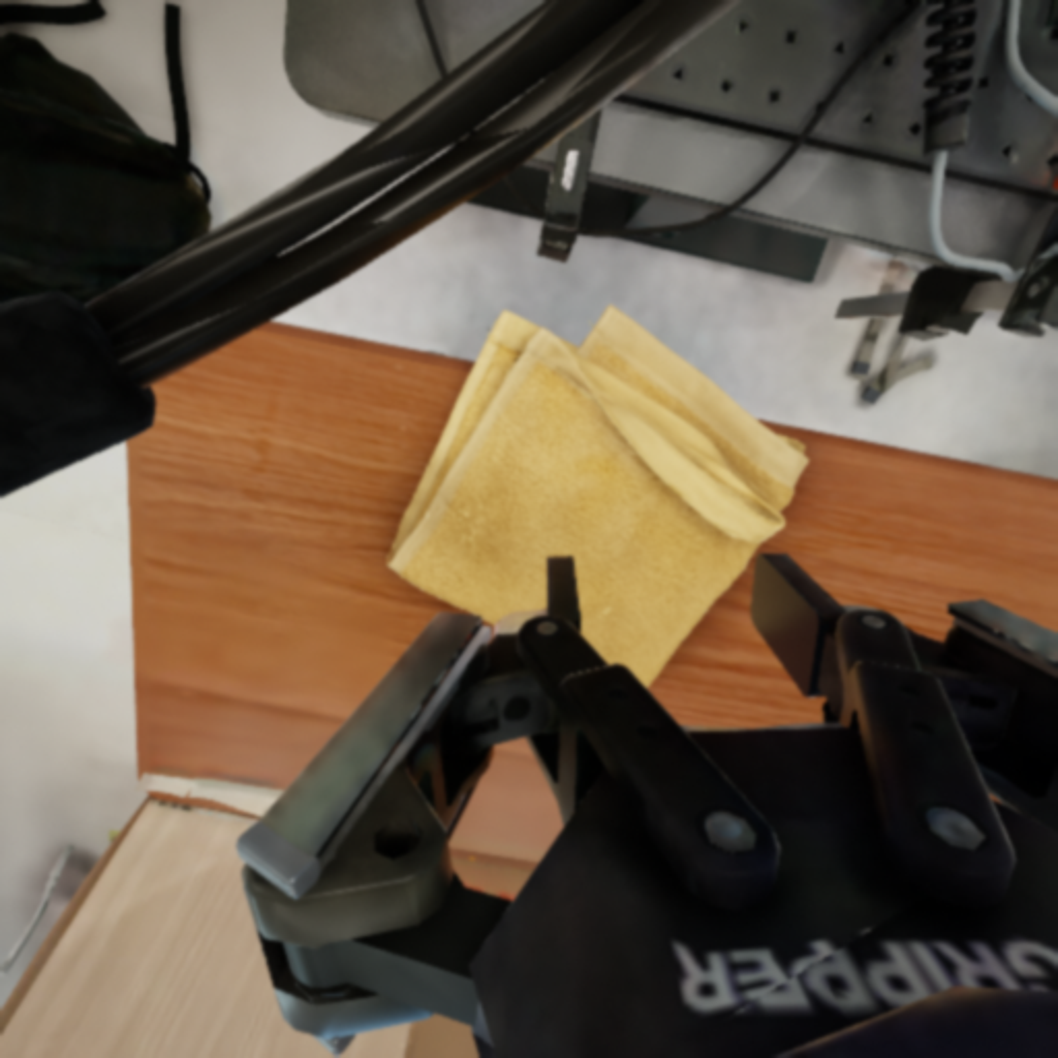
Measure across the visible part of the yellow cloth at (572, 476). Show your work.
Physical span ≈ 18.1 cm
Endpoints: (450, 413), (745, 565)
Span in the image = √((745 − 450)² + (565 − 413)²) = 332 px
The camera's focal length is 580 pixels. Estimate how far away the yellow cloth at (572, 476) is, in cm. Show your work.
Distance = focal length × physical span / span in the image = 580 × 18.1 / 332 = 31.6 cm
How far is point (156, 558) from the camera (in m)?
0.358
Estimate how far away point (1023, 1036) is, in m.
0.032
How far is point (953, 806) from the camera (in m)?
0.069
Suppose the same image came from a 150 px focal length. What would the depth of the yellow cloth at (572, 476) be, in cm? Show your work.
Distance = focal length × physical span / span in the image = 150 × 18.1 / 332 = 8.2 cm
